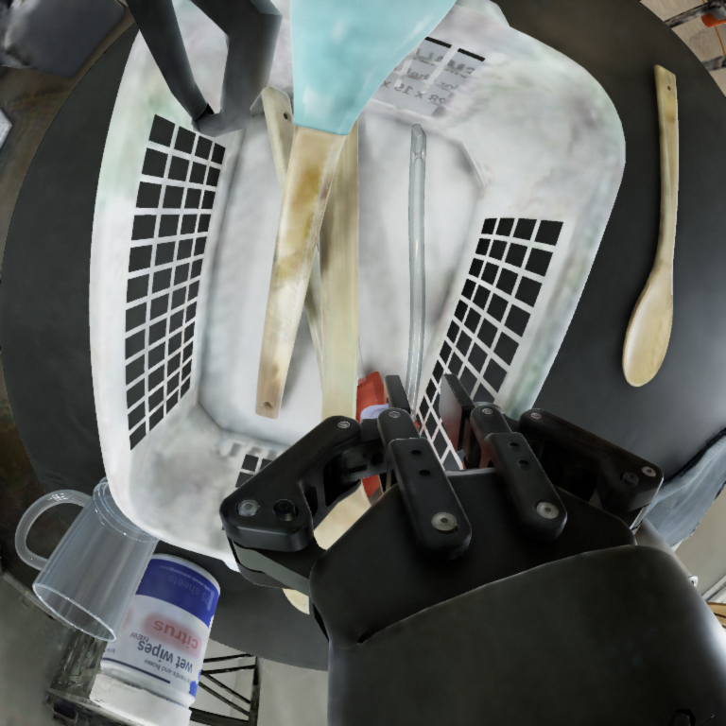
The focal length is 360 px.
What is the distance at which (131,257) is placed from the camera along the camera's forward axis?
215mm

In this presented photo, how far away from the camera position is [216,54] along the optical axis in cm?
10.9

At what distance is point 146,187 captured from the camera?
7.73 inches

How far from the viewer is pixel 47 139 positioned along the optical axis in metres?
0.17

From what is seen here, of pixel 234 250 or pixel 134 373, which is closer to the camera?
pixel 234 250

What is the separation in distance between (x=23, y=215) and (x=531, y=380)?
15.49 inches

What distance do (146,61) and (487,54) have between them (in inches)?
5.09

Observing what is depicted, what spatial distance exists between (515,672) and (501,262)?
17.6cm

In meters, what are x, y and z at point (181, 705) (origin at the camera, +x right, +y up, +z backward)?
(-0.177, -0.334, -0.196)

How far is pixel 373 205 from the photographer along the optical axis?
210 mm

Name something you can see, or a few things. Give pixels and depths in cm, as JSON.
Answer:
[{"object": "wooden spoon", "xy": [657, 289], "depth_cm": 22.9}, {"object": "black chair", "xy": [206, 717], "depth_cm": 54.4}, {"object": "spatula", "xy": [419, 315], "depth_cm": 18.3}, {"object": "clear mug", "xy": [113, 548], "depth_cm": 22.6}, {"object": "blue spoon", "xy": [336, 60], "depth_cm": 8.0}]

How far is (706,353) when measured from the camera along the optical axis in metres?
0.27

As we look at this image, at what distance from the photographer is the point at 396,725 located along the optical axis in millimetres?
26

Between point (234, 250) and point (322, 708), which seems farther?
point (322, 708)

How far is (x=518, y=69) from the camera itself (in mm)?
97

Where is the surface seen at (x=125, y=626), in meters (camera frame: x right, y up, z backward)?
(-0.248, -0.275, -0.239)

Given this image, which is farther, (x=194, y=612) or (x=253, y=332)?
(x=194, y=612)

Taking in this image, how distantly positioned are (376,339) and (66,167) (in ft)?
0.94
